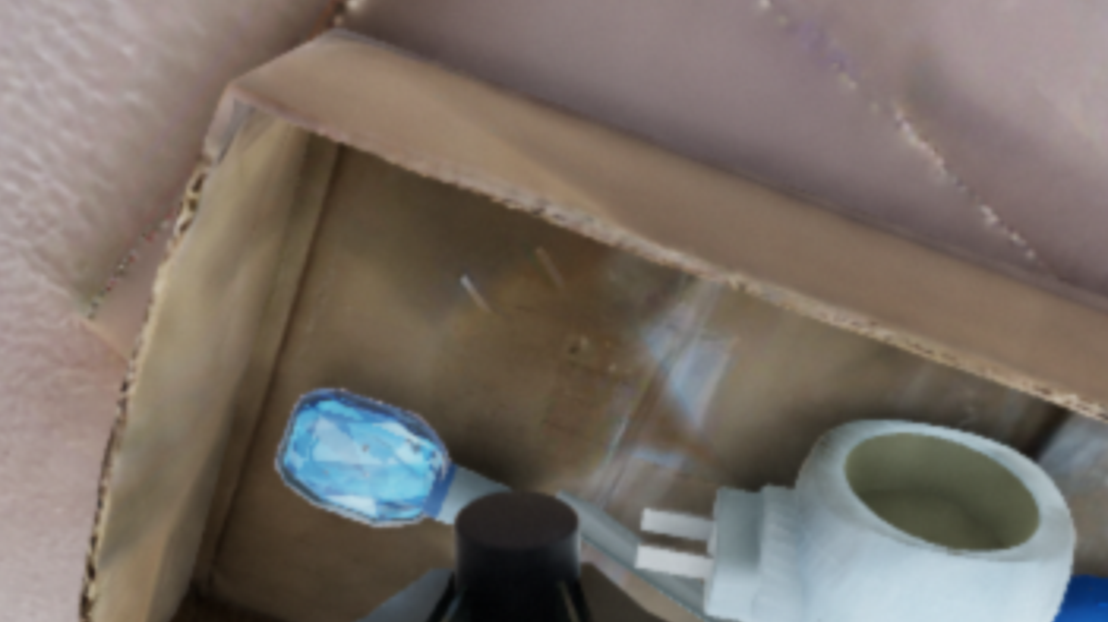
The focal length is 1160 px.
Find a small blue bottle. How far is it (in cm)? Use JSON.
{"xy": [377, 484], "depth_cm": 26.6}
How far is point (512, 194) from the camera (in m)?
0.177
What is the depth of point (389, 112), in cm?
19.1
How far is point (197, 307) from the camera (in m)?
0.217
